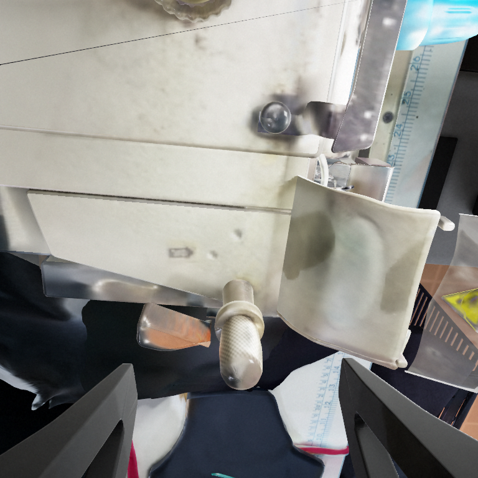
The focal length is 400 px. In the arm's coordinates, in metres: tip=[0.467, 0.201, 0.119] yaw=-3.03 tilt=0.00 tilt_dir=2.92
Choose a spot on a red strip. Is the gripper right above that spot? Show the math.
Red strip: at (315, 449)
Where the gripper would land: (235, 297)
Offset right in the image ~ 0.093 m
Offset up in the image ~ -0.344 m
Image right, in the arm's axes = (cos(yaw), sin(yaw)) = (cos(-3.03), sin(-3.03)) = (-0.994, -0.111)
Image up, in the arm's axes = (-sin(yaw), cos(yaw)) = (0.111, -0.994)
Move = offset right * image right + offset up * image up = 0.093 * (-0.994, -0.111) + (-0.344) * (0.111, -0.994) = (-0.131, 0.332) m
New position = tip + move = (0.467, 0.201) + (-0.131, 0.332) = (0.336, 0.533) m
Distance to move = sqrt((-0.131)**2 + 0.332**2) = 0.357 m
Lined up (within 0.02 m)? 0.357 >= 0.02, so no
